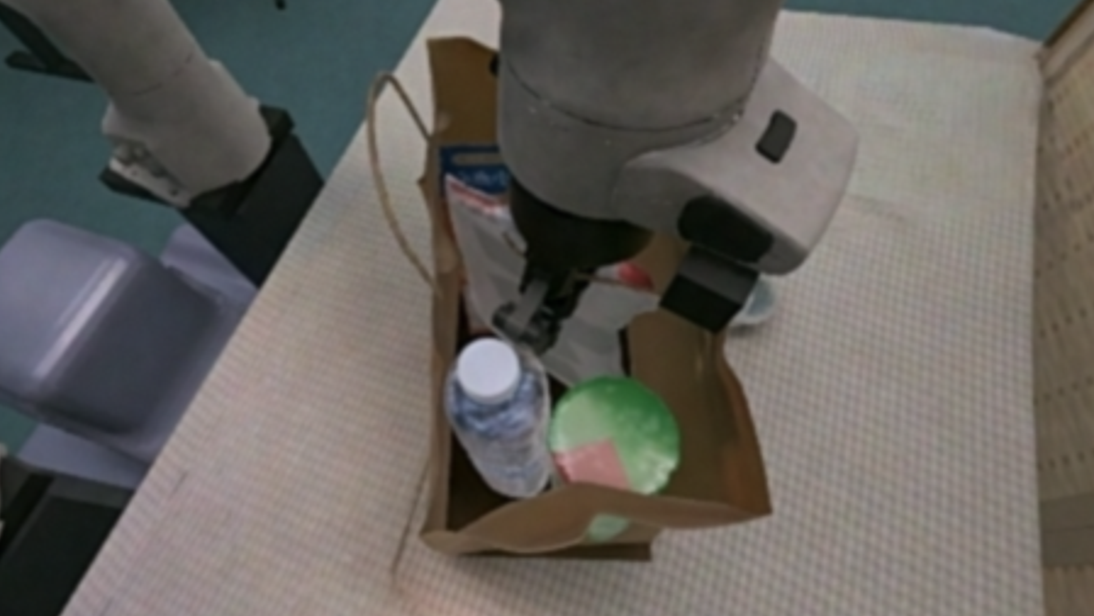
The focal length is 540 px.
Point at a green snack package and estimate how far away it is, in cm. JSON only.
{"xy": [590, 422], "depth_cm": 28.2}
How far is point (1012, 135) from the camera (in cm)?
56.0
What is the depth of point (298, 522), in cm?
48.6
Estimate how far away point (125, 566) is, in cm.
49.2
